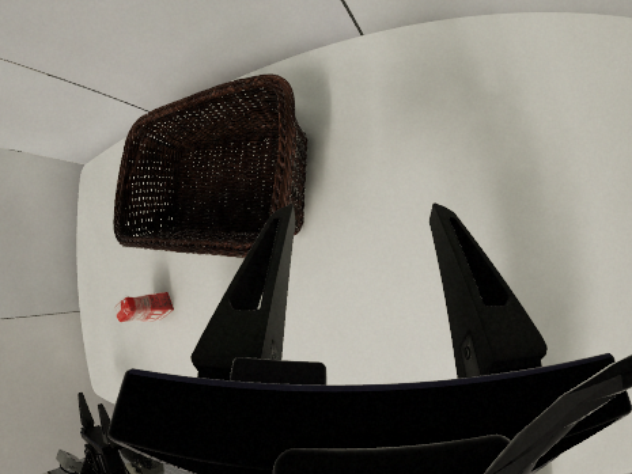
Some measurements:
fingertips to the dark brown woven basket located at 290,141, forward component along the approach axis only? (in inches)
~6.7 inches
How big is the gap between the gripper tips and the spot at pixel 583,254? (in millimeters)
~283 millimeters
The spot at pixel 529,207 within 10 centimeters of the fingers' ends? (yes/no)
No
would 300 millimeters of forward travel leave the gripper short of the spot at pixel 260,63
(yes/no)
Yes
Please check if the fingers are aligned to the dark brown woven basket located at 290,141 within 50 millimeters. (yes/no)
No
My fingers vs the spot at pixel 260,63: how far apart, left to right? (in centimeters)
Left 12.7 centimeters
